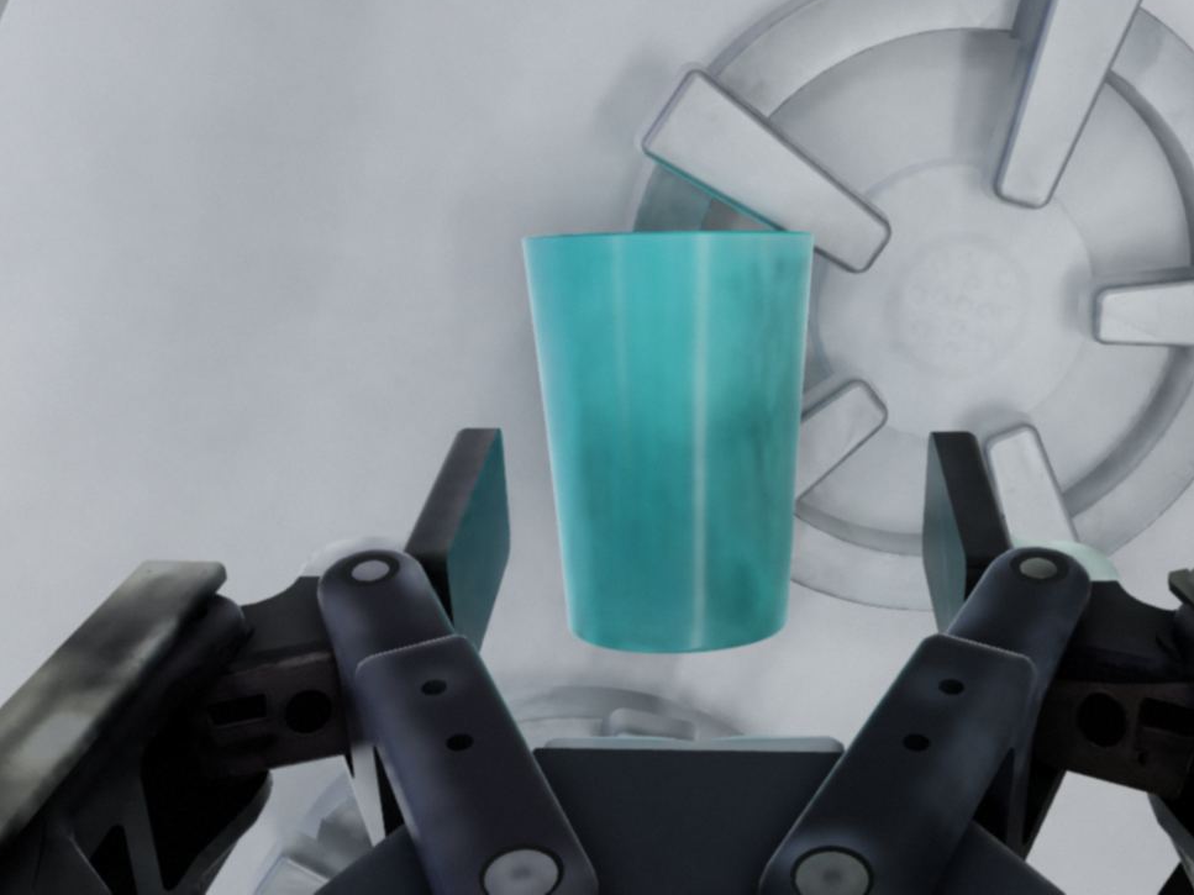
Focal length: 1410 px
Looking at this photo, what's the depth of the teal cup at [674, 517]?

approximately 22 cm

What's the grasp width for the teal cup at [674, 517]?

approximately 4 cm

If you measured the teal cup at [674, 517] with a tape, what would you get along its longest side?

approximately 7 cm

